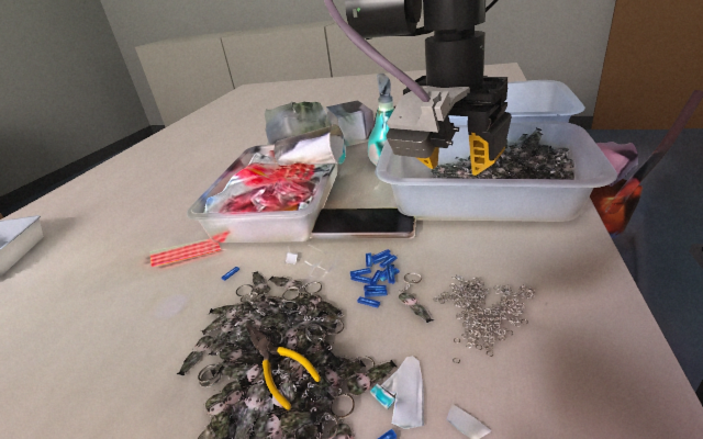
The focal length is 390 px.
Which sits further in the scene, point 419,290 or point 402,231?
point 402,231

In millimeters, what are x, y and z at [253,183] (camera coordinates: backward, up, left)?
(-672, 61, 167)

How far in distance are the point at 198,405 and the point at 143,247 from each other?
381 millimetres

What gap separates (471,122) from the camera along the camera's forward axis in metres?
0.382

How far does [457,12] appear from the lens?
0.347 metres

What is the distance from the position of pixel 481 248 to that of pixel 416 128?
283 mm

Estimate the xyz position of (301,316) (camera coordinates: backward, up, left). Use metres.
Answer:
(-0.485, -0.120, 0.061)

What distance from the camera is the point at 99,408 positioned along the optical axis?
421 millimetres

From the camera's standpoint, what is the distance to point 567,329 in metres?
0.433

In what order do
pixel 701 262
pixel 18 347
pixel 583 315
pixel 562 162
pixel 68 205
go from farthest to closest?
pixel 68 205, pixel 562 162, pixel 18 347, pixel 701 262, pixel 583 315

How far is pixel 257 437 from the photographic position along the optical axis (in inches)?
14.46

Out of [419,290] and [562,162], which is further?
[562,162]

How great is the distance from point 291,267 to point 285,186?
141 millimetres

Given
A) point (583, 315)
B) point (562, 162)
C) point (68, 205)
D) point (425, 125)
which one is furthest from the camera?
point (68, 205)

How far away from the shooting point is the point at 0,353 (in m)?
0.512

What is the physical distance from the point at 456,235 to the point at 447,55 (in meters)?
0.307

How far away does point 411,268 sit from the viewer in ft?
1.820

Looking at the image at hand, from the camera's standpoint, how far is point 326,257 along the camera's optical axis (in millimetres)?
602

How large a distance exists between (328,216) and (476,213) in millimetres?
241

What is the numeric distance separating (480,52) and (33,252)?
2.698 ft

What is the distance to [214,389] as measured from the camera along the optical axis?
0.424m

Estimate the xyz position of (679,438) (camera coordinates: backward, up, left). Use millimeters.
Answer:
(-326, -181, -271)

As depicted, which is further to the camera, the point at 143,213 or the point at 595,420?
the point at 143,213
